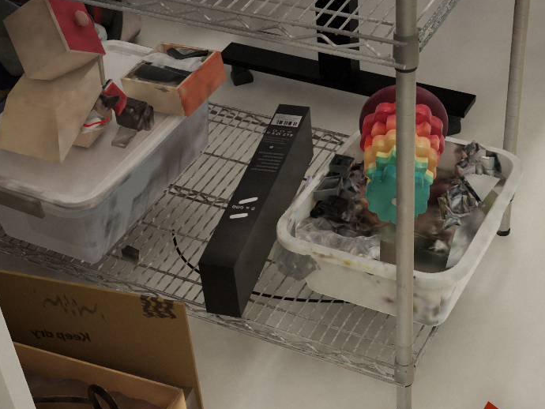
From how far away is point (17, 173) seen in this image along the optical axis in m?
1.860

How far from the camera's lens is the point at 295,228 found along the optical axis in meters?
1.748

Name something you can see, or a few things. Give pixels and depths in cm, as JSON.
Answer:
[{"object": "long black box", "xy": [283, 158], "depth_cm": 191.0}]

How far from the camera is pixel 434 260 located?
1.717 meters

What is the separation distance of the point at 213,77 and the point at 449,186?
47.5 cm

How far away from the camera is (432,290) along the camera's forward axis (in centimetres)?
163.7

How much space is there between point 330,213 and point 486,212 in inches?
12.15

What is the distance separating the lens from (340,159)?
1851 millimetres

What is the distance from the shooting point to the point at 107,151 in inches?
74.35

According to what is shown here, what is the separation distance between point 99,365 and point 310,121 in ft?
2.363

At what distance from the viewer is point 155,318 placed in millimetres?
1409

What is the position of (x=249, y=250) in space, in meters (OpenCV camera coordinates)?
(-0.039, 0.077, 1.767)

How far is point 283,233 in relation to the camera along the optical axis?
171.1cm

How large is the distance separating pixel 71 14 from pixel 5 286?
522mm

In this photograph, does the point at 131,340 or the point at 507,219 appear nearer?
the point at 131,340

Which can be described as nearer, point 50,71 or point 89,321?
point 89,321

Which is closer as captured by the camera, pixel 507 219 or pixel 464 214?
pixel 464 214

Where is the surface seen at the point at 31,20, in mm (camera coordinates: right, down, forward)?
(-396, -301, 1750)
